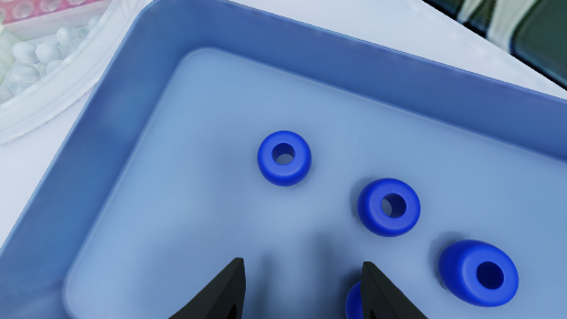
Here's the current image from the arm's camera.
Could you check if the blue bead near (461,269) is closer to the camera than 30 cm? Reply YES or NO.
YES.
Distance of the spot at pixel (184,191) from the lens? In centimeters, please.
15.8 cm.
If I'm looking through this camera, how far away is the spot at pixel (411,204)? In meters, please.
0.128 m.
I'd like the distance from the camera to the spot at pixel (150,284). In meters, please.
0.147 m.
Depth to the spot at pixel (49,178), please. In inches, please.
5.0 in.
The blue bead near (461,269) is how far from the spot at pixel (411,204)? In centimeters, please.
3.3 cm.
